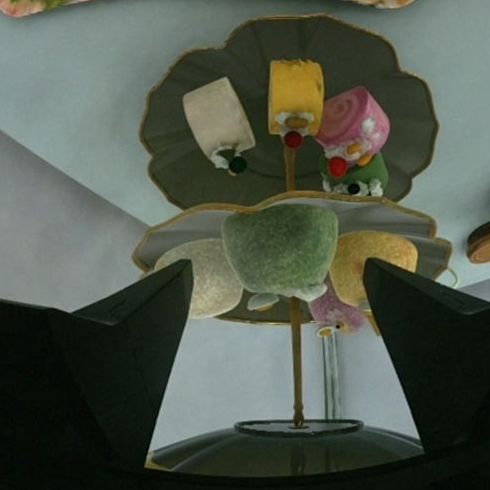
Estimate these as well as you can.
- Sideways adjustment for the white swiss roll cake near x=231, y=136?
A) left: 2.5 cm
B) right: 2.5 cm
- A
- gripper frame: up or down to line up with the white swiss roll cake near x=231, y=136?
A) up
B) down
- A
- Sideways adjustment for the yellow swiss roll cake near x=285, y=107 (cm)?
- Right: 1.0 cm.
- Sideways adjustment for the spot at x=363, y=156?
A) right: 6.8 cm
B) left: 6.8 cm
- A
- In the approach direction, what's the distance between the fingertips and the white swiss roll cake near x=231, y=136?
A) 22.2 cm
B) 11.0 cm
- B
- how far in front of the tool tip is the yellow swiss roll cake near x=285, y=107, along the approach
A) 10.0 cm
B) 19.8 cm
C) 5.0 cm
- A
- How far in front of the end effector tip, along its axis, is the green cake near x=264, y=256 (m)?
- 0.012 m.
